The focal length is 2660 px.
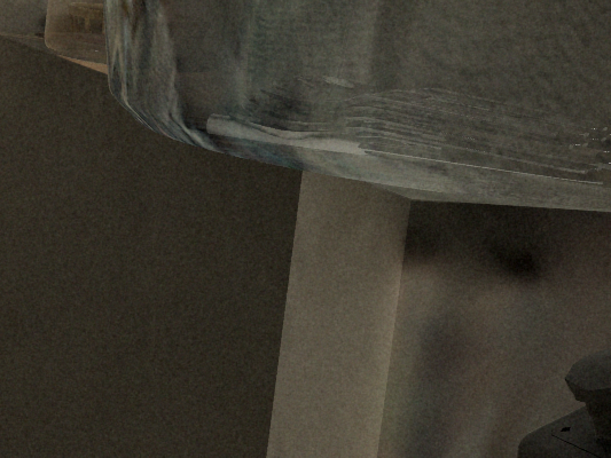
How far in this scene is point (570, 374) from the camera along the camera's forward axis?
1013mm

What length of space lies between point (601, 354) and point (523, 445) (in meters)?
0.050

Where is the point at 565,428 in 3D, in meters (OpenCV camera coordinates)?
(0.102, 0.078, 1.038)

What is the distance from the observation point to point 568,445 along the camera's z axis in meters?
1.023

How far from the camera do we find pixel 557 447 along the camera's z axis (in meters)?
1.024

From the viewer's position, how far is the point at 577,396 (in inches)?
39.48

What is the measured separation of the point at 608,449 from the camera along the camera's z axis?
1010 mm

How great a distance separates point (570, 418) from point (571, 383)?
4.2 cm

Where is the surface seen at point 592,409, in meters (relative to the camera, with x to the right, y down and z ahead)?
(0.109, 0.068, 1.007)

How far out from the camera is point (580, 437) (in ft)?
3.365

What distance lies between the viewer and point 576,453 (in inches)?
39.94

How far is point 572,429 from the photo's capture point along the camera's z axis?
40.72 inches

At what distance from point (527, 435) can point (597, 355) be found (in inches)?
1.80

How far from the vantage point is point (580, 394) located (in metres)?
1.000

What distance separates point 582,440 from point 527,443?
2.5 cm

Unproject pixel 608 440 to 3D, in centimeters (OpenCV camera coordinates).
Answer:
(11.5, 8.0, 100.9)

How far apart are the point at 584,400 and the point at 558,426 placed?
43 millimetres
